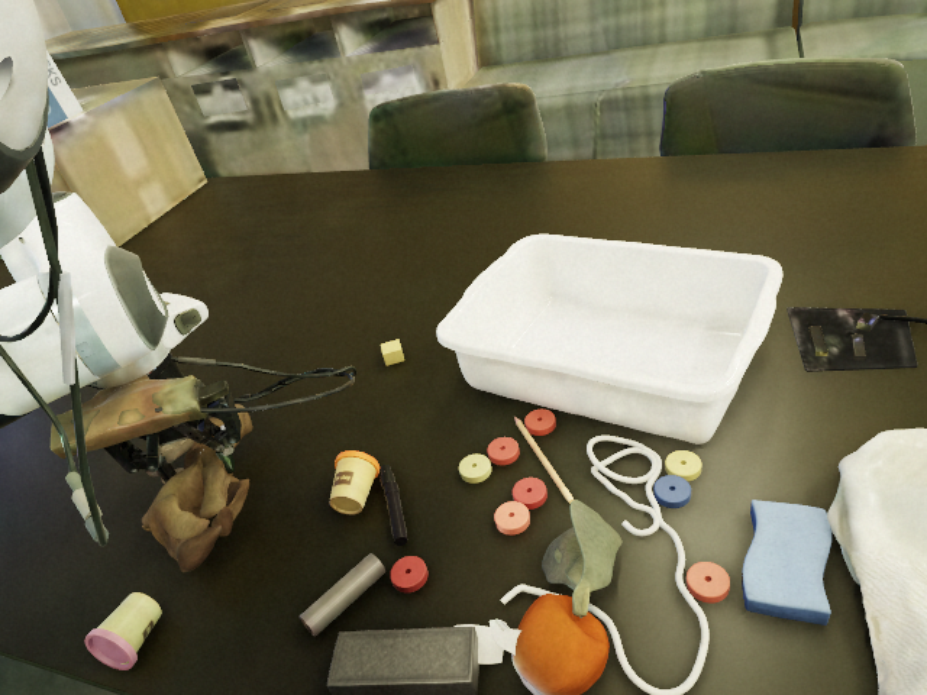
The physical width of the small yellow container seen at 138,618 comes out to 3.9 centimeters.
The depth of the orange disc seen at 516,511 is 70.8 centimeters.
